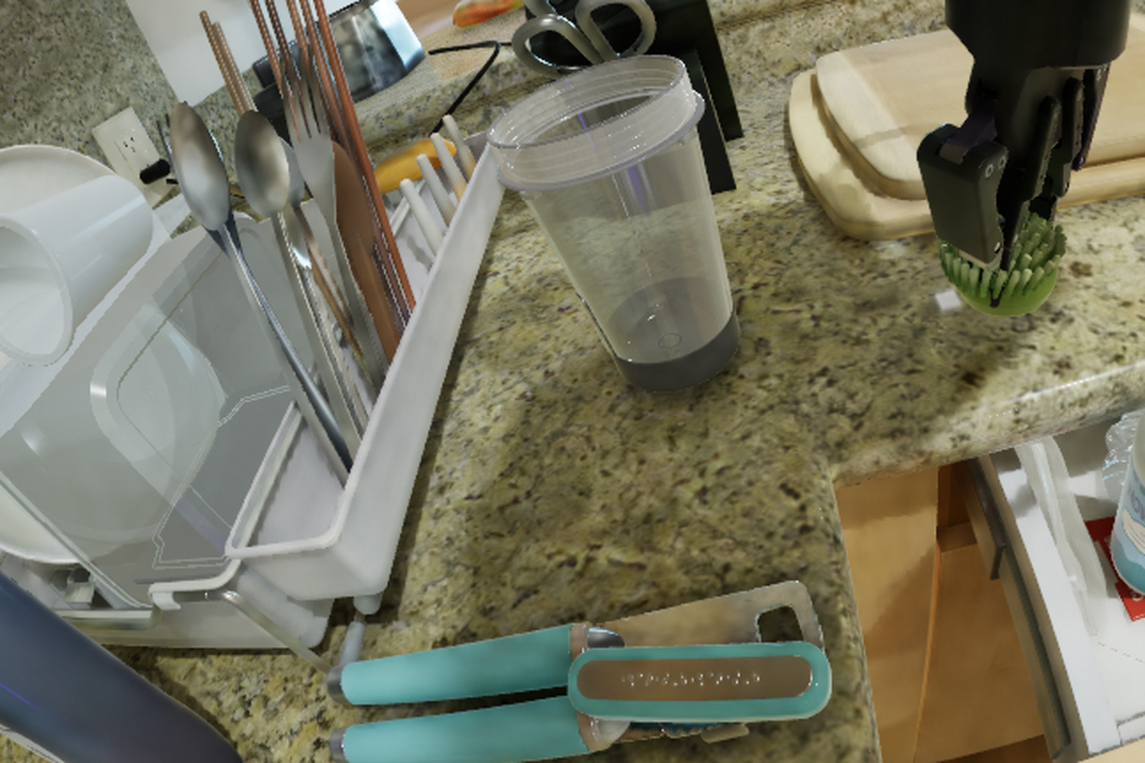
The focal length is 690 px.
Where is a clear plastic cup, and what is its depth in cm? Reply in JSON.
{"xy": [643, 161], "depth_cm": 28.3}
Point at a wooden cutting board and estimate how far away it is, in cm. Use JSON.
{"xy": [836, 186], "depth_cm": 44.7}
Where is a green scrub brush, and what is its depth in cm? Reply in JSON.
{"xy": [1037, 278], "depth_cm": 26.2}
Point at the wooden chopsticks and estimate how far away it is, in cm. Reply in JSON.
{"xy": [337, 62], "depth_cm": 33.0}
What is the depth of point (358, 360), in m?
0.36
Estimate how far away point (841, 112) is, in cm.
49.6
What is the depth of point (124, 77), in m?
0.62
